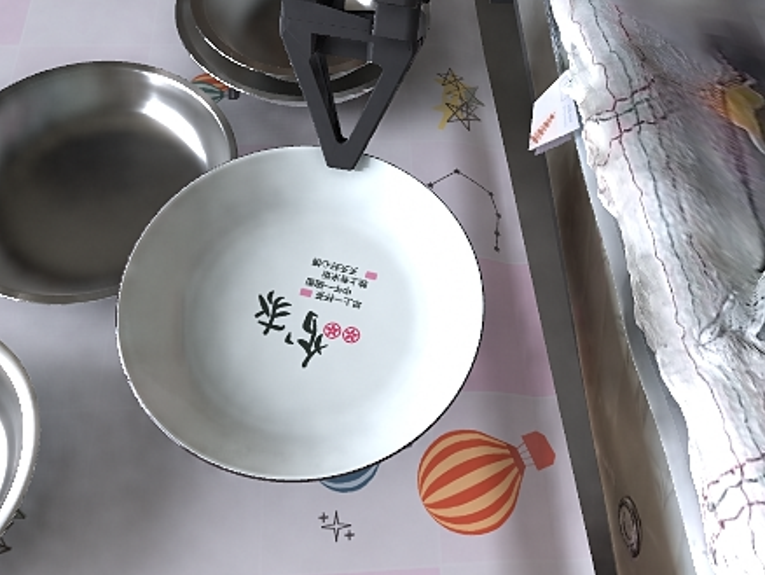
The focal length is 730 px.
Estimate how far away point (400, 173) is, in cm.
38.9
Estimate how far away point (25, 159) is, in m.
0.50
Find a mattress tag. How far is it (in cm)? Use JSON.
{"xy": [547, 123], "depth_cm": 53.8}
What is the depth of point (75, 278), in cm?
45.7
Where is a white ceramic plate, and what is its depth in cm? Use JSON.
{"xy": [306, 268], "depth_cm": 38.8}
